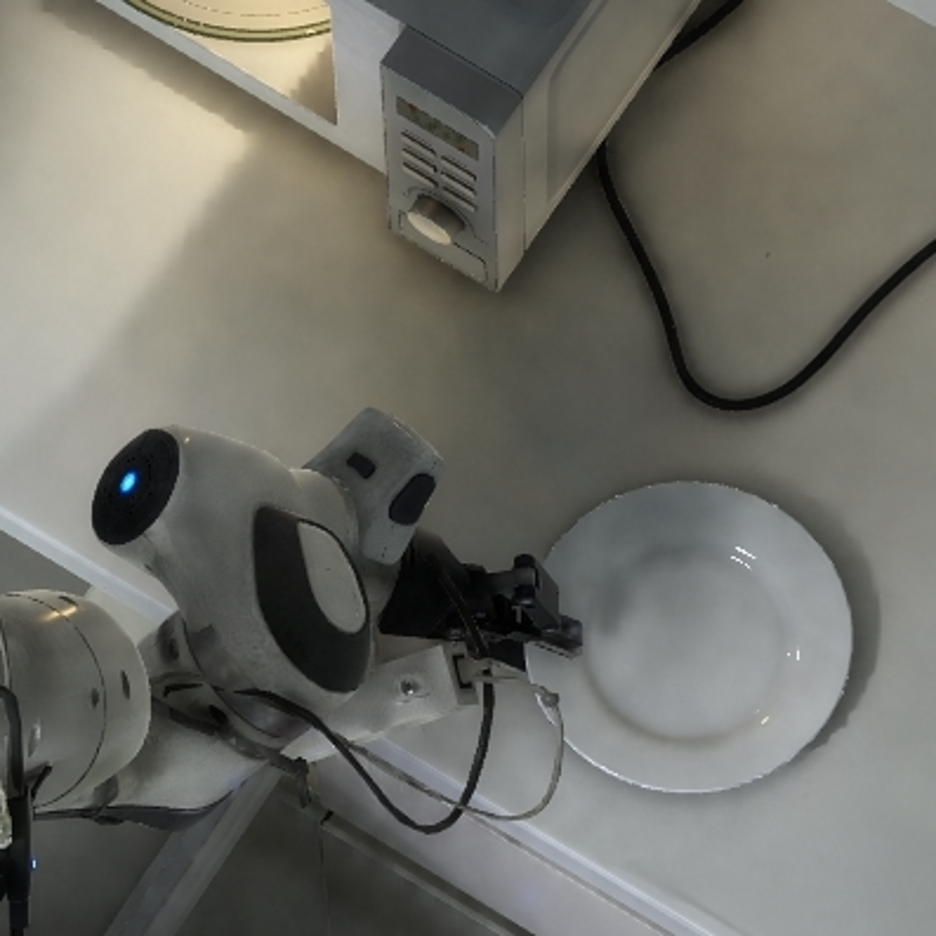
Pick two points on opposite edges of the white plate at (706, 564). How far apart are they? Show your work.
Physical size ≈ 18.9 cm
Edges: (656, 789), (726, 485)
Size in pixels = sqrt((726 - 656)^2 + (789 - 485)^2) = 312 px
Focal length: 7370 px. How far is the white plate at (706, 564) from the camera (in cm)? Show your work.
Depth = focal length * physical size / size in pixels = 7370 * 18.9 / 312 = 446.5 cm
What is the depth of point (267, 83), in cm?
432.7
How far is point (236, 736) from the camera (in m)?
3.963
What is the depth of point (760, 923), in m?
4.196
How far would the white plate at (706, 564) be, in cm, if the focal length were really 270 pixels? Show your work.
Depth = focal length * physical size / size in pixels = 270 * 18.9 / 312 = 16.4 cm
